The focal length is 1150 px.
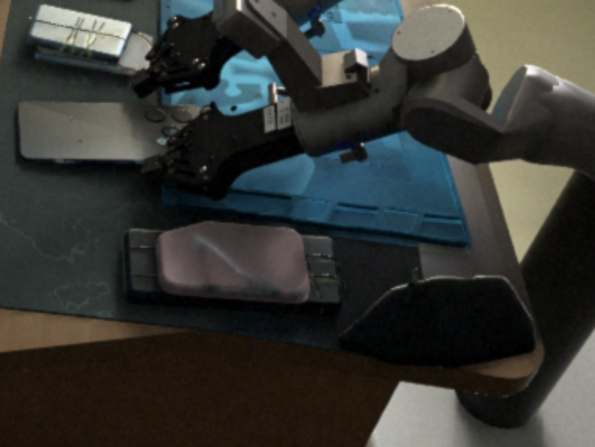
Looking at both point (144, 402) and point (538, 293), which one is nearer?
point (144, 402)

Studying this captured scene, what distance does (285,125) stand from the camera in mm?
940

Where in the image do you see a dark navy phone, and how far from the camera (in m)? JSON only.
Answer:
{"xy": [323, 290], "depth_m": 0.956}

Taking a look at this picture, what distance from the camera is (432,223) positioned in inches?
42.38

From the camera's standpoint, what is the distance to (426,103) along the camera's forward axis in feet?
2.894

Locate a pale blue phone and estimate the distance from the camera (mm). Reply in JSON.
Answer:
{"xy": [116, 36], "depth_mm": 1120}

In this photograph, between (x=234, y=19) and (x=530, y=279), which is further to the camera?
(x=530, y=279)

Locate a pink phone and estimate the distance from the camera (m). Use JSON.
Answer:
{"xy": [231, 263], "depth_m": 0.933}

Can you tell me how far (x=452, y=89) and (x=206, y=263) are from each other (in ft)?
0.773

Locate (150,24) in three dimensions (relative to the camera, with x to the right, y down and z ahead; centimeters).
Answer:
(-15.0, -20.2, 118.7)

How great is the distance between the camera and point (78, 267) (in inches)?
36.24

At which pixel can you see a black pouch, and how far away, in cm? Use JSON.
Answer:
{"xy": [482, 309], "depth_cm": 99.6}

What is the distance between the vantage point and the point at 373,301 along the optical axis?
98.3 centimetres

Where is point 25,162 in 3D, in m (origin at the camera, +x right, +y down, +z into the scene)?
(-0.234, -0.052, 0.991)

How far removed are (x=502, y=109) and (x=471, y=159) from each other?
0.150 feet

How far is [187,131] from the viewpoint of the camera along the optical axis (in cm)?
98.2

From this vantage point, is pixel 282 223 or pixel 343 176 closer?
pixel 282 223

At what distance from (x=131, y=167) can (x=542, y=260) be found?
0.650 m

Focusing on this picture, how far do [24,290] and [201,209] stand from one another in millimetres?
184

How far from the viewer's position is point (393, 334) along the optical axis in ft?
3.106

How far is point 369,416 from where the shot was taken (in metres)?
1.105
